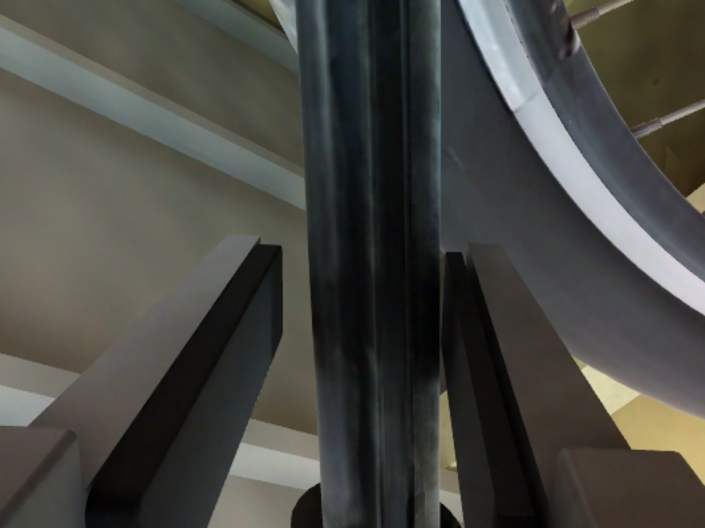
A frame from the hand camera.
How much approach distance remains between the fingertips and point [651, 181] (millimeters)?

About 124 mm.

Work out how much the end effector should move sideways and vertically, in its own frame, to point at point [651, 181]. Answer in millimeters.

Right by 84 mm and down by 14 mm.

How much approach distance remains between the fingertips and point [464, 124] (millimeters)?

About 98 mm.

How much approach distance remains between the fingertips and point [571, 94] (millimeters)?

About 108 mm.

